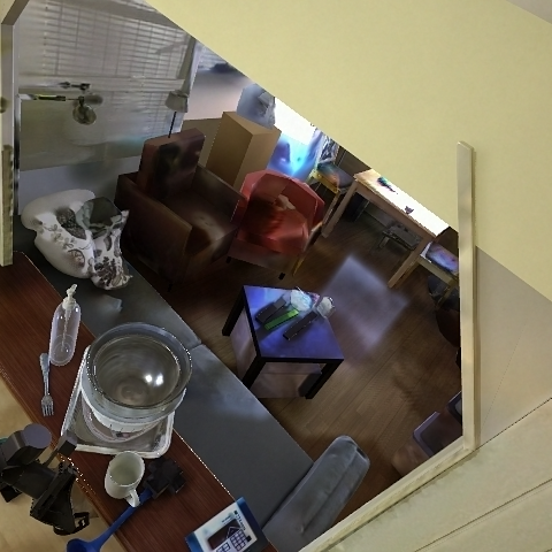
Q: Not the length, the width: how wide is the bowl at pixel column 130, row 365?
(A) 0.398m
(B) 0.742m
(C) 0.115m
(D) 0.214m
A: D
